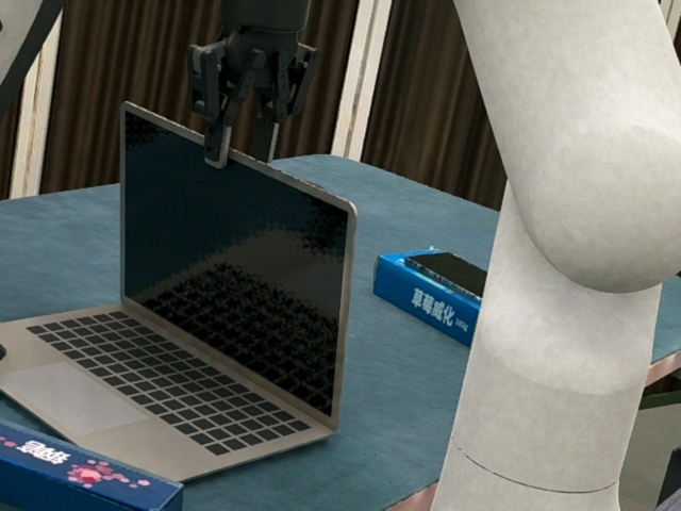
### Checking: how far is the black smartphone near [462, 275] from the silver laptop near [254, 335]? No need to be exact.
Approximately 0.4 m.

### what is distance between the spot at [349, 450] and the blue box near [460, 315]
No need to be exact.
Approximately 0.3 m.

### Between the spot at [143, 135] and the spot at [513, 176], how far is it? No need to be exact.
Approximately 0.6 m.

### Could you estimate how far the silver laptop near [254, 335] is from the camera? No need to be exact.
Approximately 1.2 m.

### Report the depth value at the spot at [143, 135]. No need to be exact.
Approximately 1.3 m.

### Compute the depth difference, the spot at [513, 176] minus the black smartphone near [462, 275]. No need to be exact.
Approximately -0.7 m.

